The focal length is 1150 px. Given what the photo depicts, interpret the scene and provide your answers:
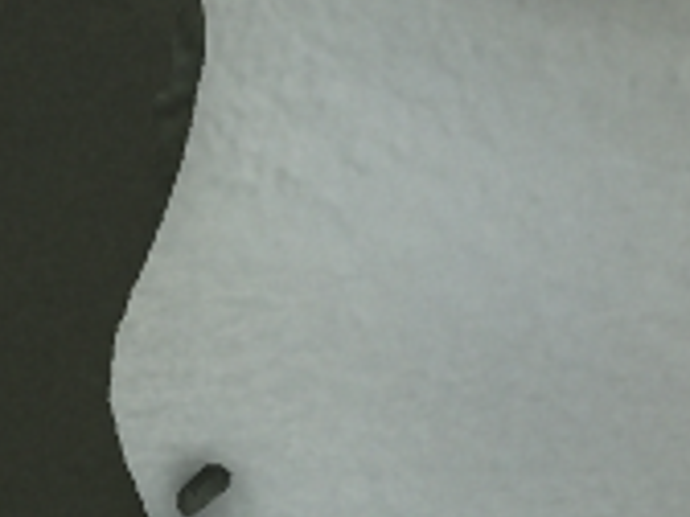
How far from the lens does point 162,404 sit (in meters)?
0.30

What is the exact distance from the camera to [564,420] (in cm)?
30.9

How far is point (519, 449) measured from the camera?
312 mm

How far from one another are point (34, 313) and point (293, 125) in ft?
0.26

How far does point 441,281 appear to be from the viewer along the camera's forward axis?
0.29 m

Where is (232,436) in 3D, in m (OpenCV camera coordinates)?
(-0.029, 0.046, 0.305)

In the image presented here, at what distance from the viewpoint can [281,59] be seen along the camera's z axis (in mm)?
261

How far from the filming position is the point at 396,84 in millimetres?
266

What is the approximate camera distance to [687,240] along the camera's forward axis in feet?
0.95

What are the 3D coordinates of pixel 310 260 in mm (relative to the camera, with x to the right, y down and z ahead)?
(-8, 0, 284)

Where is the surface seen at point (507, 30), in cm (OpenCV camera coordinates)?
(3.7, -5.2, 26.2)

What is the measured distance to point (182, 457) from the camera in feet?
1.00

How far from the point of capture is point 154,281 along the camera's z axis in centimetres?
28.4

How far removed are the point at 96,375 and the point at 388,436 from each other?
77 millimetres

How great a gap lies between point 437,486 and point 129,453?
8.2 centimetres
